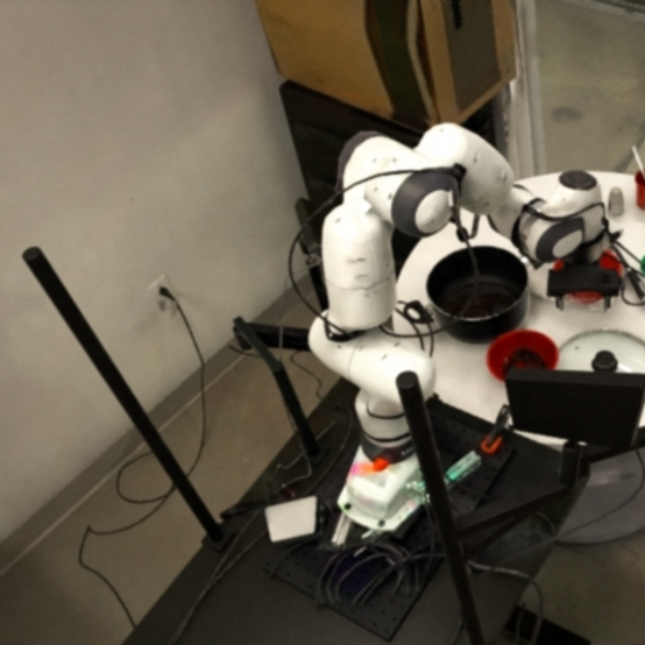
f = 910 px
Q1. I'm curious how wide the flat white box located at 300,523 is. (Unit: meters) Leave out the unit.
A1. 0.10

Q2. Can you tell how far the red bowl located at 504,342 is from the camera (meters)? Leave out the unit.
A2. 2.11

